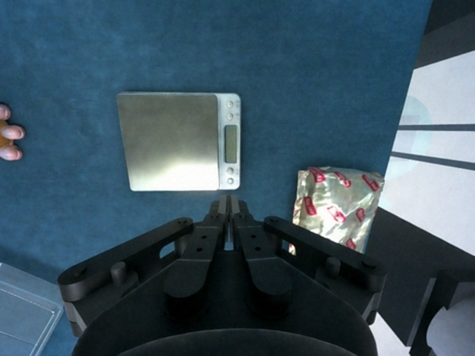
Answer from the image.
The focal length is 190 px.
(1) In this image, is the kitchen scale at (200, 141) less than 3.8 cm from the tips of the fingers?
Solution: nope
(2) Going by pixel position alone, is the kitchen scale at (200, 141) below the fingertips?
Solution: Nope.
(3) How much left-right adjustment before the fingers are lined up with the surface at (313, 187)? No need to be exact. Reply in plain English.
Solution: Centering the tool tip on the surface at (313, 187) calls for a sideways translation of 9 cm right.
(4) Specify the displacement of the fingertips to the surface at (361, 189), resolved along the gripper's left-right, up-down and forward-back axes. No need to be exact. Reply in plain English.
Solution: The three-part move needed to put the fingertips on the surface at (361, 189) is 14 cm right, 0 cm up and 4 cm forward.
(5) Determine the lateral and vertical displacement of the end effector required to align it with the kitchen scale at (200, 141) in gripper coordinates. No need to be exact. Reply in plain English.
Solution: In the gripper's frame, pointing the fingers straight at the kitchen scale at (200, 141) calls for a shift of 3 cm left and 5 cm up.
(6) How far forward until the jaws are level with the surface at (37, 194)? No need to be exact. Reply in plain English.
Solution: Projected onto the approach axis, the distance from the fingertips to the surface at (37, 194) comes to 7 cm.
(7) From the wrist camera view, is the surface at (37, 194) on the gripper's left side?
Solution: yep
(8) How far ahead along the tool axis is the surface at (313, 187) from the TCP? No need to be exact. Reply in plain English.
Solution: The axial distance from the jaws to the surface at (313, 187) is 5 cm.
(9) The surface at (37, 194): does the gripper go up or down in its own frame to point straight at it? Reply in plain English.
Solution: For pointing at the surface at (37, 194), the required vertical shift in the tool frame is down.
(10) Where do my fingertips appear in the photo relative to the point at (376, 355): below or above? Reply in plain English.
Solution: The fingertips appear above the point at (376, 355) in the photo.
